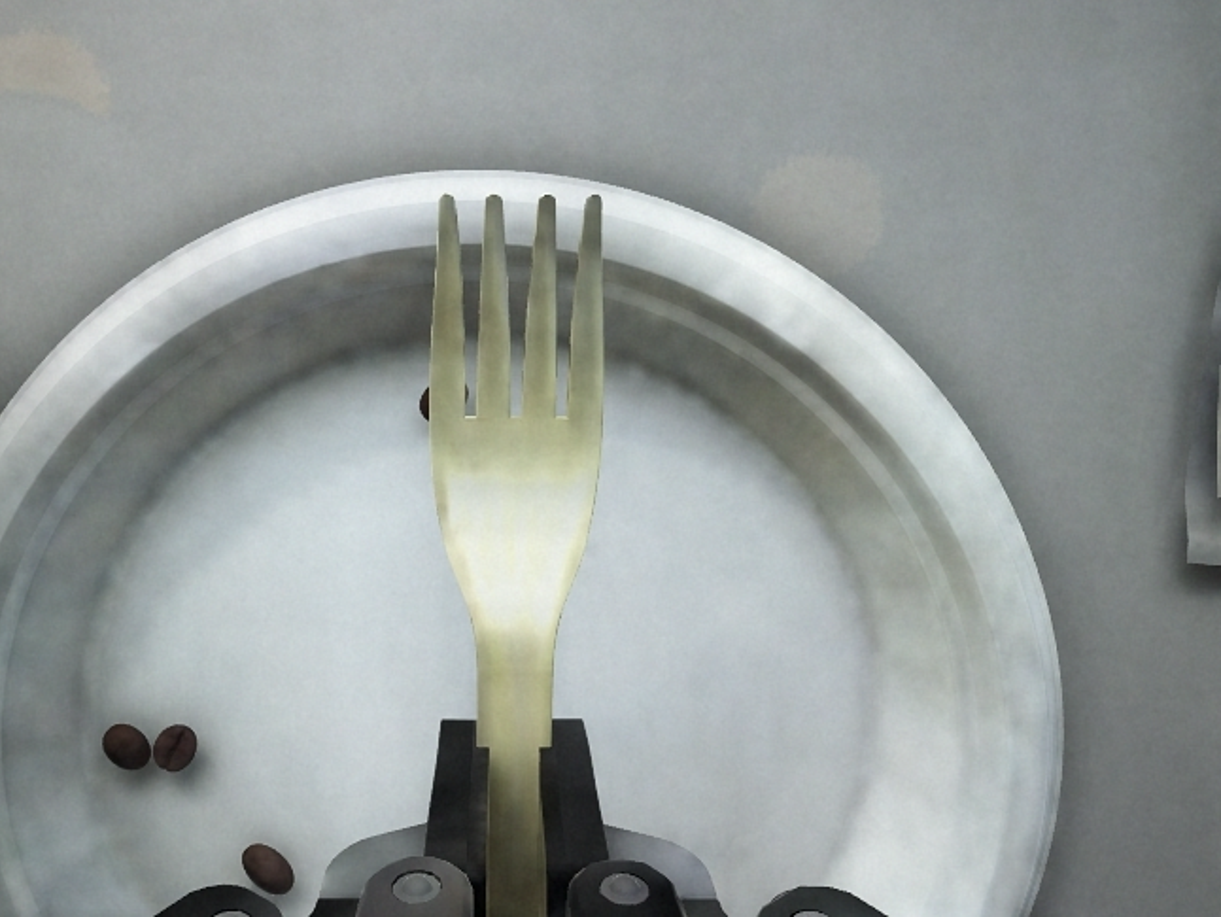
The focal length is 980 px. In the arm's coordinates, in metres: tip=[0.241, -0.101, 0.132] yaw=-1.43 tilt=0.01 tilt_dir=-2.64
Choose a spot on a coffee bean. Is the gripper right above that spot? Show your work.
Coffee bean: pixel (271, 866)
Where the gripper would land: (506, 634)
Error right in the image ≈ -0.048 m
Error up in the image ≈ -0.049 m
Image right, in the arm's axes = (cos(yaw), sin(yaw)) = (cos(-1.43), sin(-1.43)) = (0.140, -0.990)
Image up, in the arm's axes = (-sin(yaw), cos(yaw)) = (0.990, 0.140)
Move = error right × image right + error up × image up = -0.048 × (0.140, -0.990) + (-0.049) × (0.990, 0.140) = (-0.055, 0.041) m
Goal = tip + move = (0.241, -0.101) + (-0.055, 0.041) = (0.186, -0.060) m
Distance to move = √((-0.055)² + 0.041²) = 0.069 m
Lined up (within 0.02 m)? 0.069 ≥ 0.02, so no
